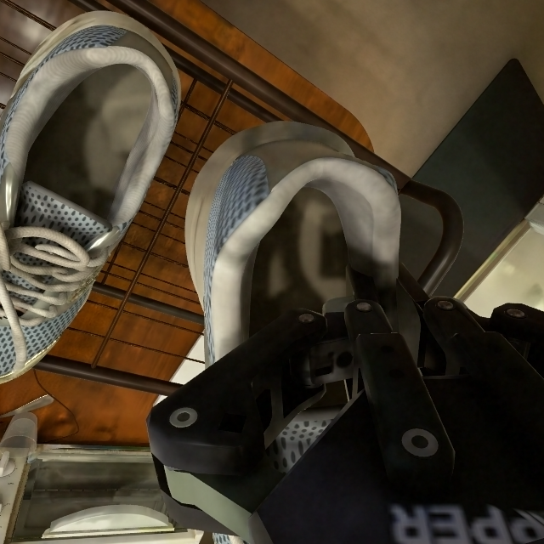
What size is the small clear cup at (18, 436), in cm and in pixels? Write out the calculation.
True span: about 7.1 cm
Opposite edges: (18, 414), (18, 458)
Span in the image = 458 - 414 = 44 px
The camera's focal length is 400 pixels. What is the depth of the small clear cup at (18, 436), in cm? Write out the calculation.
Distance from the camera = focal length * true span / span in the image = 400 * 7.1 / 44 = 64.5 cm
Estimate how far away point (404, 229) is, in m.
1.785
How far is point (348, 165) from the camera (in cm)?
12.1
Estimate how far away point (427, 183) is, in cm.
172.0
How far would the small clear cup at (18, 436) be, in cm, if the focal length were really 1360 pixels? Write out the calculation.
Distance from the camera = focal length * true span / span in the image = 1360 * 7.1 / 44 = 219.5 cm
